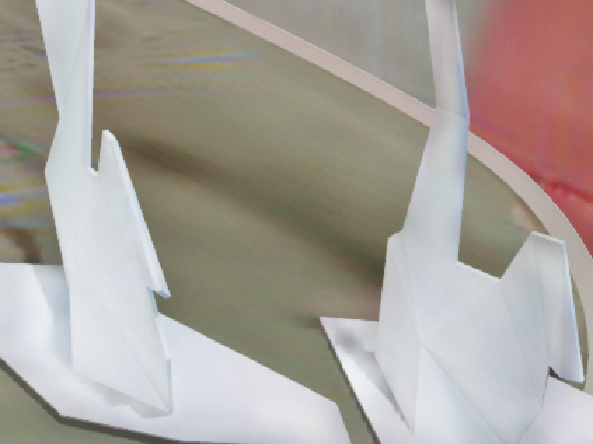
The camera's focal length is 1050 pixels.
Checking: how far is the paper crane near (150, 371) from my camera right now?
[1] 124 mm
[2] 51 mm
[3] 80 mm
1

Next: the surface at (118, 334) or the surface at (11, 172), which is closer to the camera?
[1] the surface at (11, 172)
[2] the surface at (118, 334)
2

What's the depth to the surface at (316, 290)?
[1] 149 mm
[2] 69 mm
1

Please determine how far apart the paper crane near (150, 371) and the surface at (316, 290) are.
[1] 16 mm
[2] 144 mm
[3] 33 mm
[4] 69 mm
3

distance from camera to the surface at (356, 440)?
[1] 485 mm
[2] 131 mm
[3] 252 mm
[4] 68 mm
2

